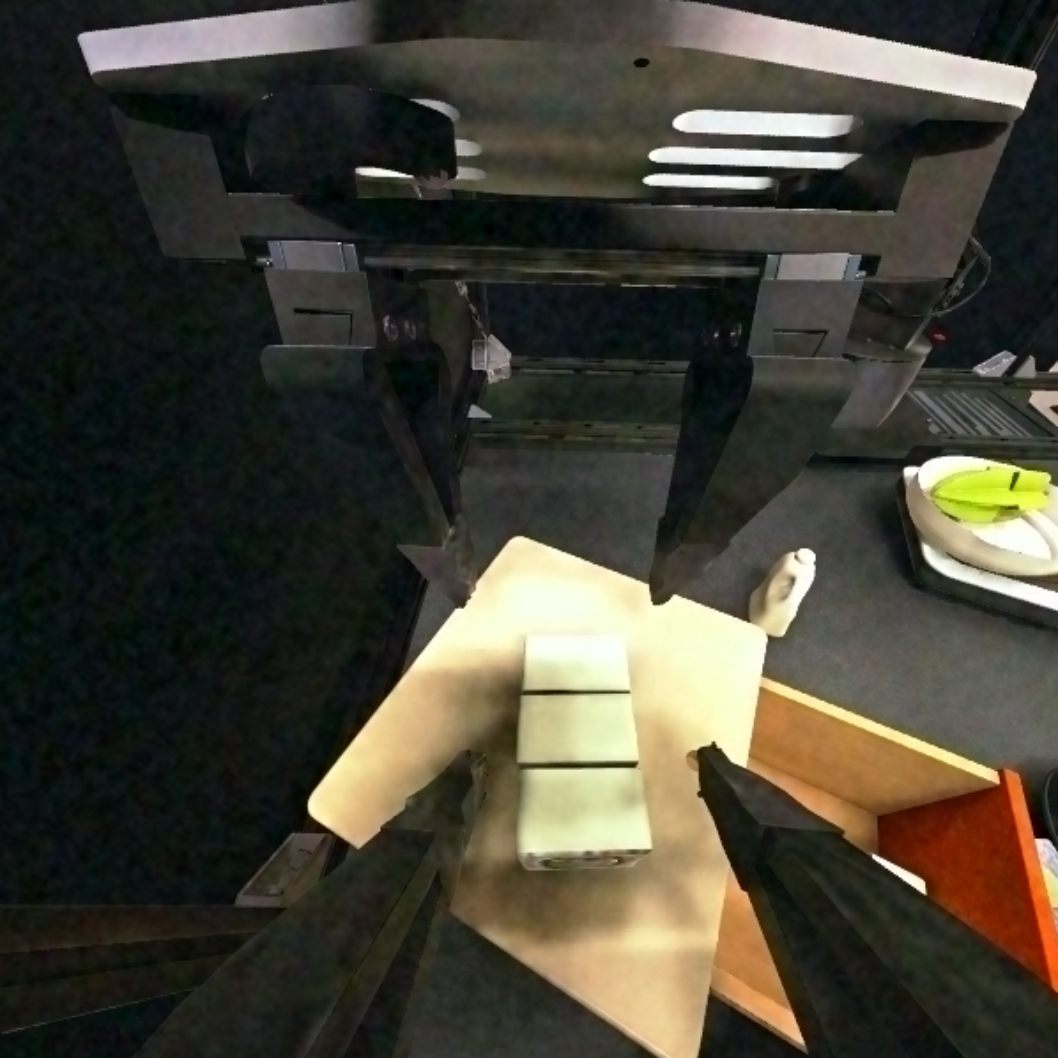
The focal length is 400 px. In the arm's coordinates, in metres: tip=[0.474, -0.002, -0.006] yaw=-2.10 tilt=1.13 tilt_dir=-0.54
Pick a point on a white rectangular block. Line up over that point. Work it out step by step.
White rectangular block: pixel (611, 736)
Where the gripper would land: (582, 792)
Offset right in the image ≈ 0.007 m
Offset up in the image ≈ 0.008 m
Image right, in the arm's axes = (cos(yaw), sin(yaw)) = (cos(-2.10), sin(-2.10)) = (-0.505, -0.863)
Image up, in the arm's axes = (-sin(yaw), cos(yaw)) = (0.863, -0.505)
Move = offset right × image right + offset up × image up = 0.007 × (-0.505, -0.863) + 0.008 × (0.863, -0.505) = (0.003, -0.010) m
Goal = tip + move = (0.474, -0.002) + (0.003, -0.010) = (0.477, -0.012) m
Length of the move = √(0.003² + (-0.010)²) = 0.010 m
Already lined up (within 0.02 m)? 0.010 < 0.02, so yes
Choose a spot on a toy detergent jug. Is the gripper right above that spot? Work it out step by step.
Toy detergent jug: pixel (770, 607)
Where the gripper would land: (582, 792)
Offset right in the image ≈ 0.144 m
Offset up in the image ≈ 0.132 m
Image right, in the arm's axes = (cos(yaw), sin(yaw)) = (cos(-2.10), sin(-2.10)) = (-0.505, -0.863)
Image up, in the arm's axes = (-sin(yaw), cos(yaw)) = (0.863, -0.505)
Move = offset right × image right + offset up × image up = 0.144 × (-0.505, -0.863) + 0.132 × (0.863, -0.505) = (0.041, -0.191) m
Goal = tip + move = (0.474, -0.002) + (0.041, -0.191) = (0.515, -0.193) m
Length of the move = √(0.041² + (-0.191)²) = 0.195 m
Lined up (within 0.02 m)? 0.195 ≥ 0.02, so no
